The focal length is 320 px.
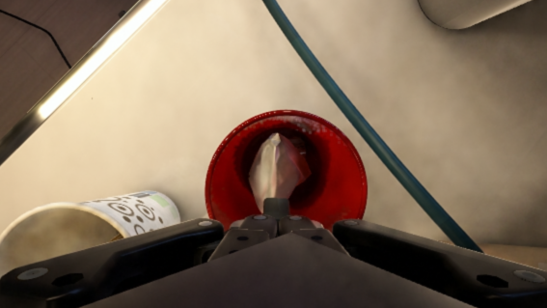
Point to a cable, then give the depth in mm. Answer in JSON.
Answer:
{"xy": [353, 111], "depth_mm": 193}

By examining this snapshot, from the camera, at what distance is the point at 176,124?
0.932 feet

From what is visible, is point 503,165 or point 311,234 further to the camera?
point 503,165

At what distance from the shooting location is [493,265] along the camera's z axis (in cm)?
7.7

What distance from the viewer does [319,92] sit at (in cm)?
28.1

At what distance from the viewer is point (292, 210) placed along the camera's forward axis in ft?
0.866

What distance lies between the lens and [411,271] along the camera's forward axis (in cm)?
8.8

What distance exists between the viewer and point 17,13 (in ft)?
3.629

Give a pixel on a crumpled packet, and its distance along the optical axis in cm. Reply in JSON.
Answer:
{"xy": [269, 174], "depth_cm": 19.8}

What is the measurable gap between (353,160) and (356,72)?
0.131 metres

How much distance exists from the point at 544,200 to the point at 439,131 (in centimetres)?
11.6

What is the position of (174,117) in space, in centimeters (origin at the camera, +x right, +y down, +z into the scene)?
(-8.9, -3.3, 28.3)

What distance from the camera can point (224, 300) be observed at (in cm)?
1.9

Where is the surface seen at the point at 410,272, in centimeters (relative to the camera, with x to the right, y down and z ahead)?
(3.8, 3.3, 8.9)

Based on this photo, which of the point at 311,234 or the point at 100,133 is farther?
the point at 100,133

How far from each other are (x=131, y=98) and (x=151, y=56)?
0.041 meters

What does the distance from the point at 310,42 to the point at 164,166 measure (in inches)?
6.76

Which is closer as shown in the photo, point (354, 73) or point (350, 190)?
point (350, 190)

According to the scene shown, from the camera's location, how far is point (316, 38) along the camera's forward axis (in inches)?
10.91
